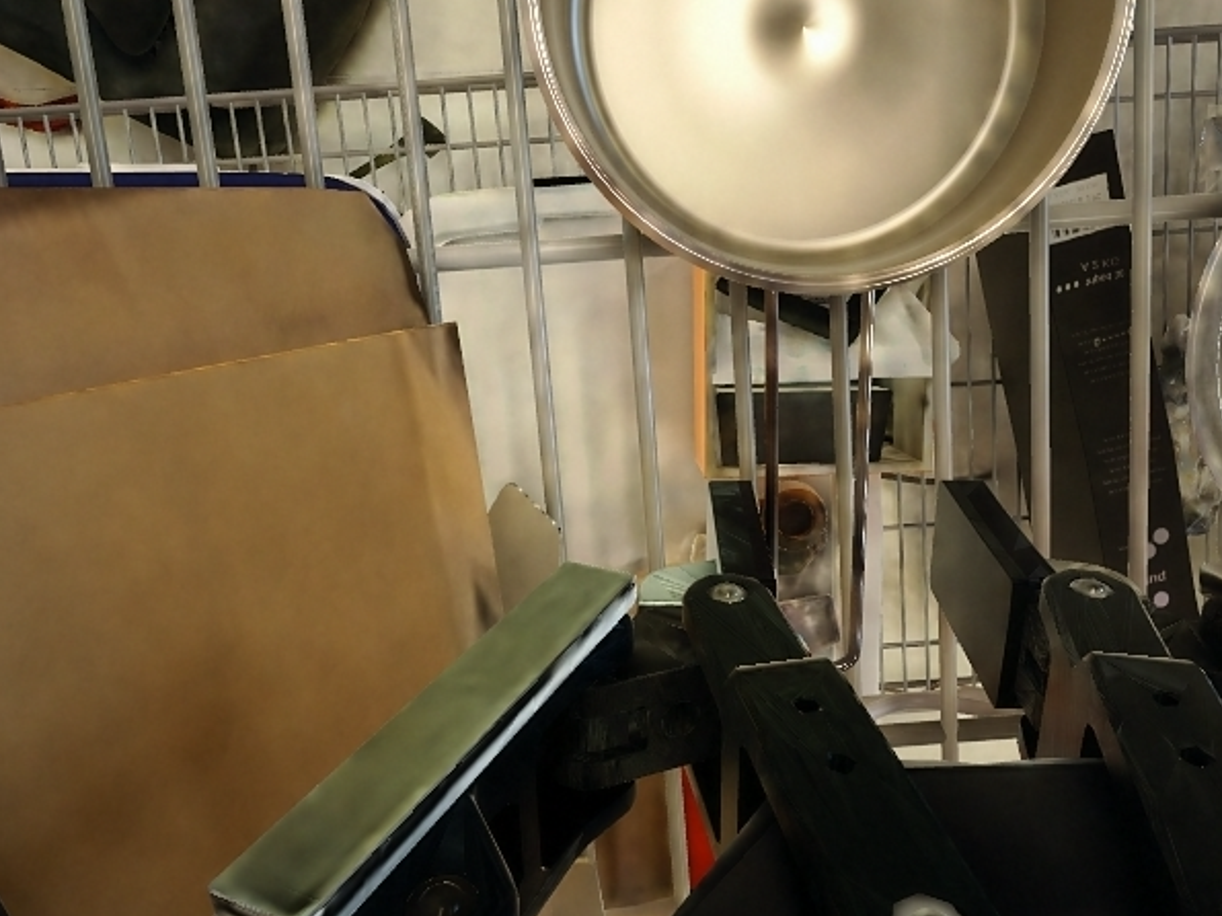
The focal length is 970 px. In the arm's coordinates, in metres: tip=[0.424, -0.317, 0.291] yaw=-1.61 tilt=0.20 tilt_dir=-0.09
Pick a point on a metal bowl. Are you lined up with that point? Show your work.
Metal bowl: pixel (818, 19)
Where the gripper would land: (706, 360)
Gap right in the picture ≈ -0.002 m
Gap up in the picture ≈ 0.091 m
Picture right, in the arm's axes = (cos(yaw), sin(yaw)) = (cos(-1.61), sin(-1.61)) = (-0.039, -0.999)
Picture up, in the arm's axes = (-sin(yaw), cos(yaw)) = (0.999, -0.039)
Move = gap right × picture right + gap up × picture up = -0.002 × (-0.039, -0.999) + 0.091 × (0.999, -0.039) = (0.091, -0.002) m
Target = tip + move = (0.424, -0.317) + (0.091, -0.002) = (0.515, -0.319) m
Length of the move = √(0.091² + (-0.002)²) = 0.091 m
Lined up (within 0.02 m)? 0.091 ≥ 0.02, so no
